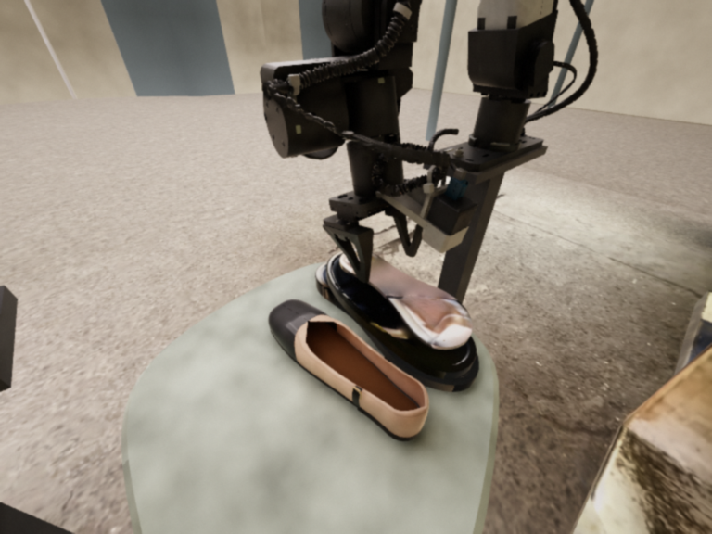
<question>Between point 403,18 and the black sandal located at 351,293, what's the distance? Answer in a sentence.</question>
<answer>It comes to 27.4 cm.</answer>
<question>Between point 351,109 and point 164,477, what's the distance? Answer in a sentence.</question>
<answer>It comes to 35.7 cm.</answer>
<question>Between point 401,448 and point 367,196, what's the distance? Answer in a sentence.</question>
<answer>It comes to 24.3 cm.</answer>
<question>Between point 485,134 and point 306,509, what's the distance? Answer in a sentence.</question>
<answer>It comes to 45.7 cm.</answer>
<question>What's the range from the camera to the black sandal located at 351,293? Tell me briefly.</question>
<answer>Approximately 37.7 cm.</answer>
